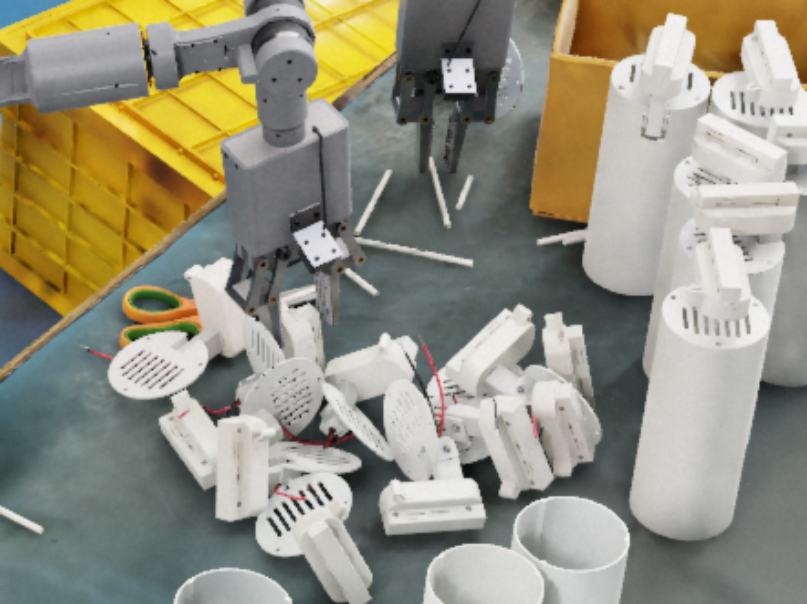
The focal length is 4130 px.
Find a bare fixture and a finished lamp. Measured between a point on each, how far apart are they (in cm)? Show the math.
Bare fixture: pixel (263, 395), depth: about 330.3 cm
Finished lamp: pixel (709, 367), depth: about 318.5 cm
Gap across the image: about 34.3 cm
Depth gap = 330.3 - 318.5 = 11.8 cm
Total distance = sqrt(gap across the image^2 + depth gap^2) = sqrt(34.3^2 + 11.8^2) = 36.3 cm
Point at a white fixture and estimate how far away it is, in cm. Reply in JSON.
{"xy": [190, 356], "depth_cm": 338.3}
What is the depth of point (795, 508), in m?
3.330
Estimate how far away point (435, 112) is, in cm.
375.3
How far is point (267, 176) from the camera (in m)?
3.211
